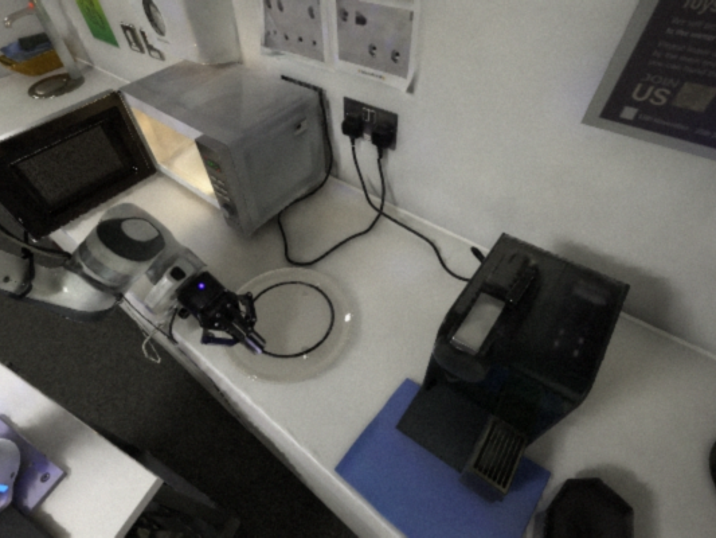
* **the blue mat @ 388,462 to the socket @ 368,129 straight line:** 0.67 m
* **the microwave glass plate @ 262,367 to the black coffee machine @ 563,314 straight line:** 0.49 m
* **the surface at 82,80 to the surface at 207,530 straight line:** 1.79 m
* **the surface at 434,147 to the surface at 219,180 straight line:** 0.45 m
* **the surface at 495,205 to the surface at 571,444 straight line:** 0.44 m
* **the black coffee machine @ 563,314 vs the socket @ 368,129 farther:** The socket
* **depth to the microwave glass plate @ 262,367:** 0.69 m
